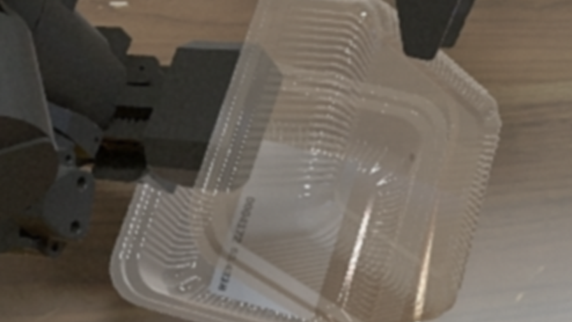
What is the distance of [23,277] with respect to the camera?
66.1 cm

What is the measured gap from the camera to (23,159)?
44.4cm

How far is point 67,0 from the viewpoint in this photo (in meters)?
0.532

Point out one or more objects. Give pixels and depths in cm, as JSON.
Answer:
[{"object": "clear clamshell container", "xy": [361, 229], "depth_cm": 50.4}]

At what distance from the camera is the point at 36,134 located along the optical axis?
43.9cm

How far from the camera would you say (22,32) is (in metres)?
0.468

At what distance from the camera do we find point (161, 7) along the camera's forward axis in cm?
72.5

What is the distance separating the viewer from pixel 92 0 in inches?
28.69

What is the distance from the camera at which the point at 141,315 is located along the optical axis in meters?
0.650
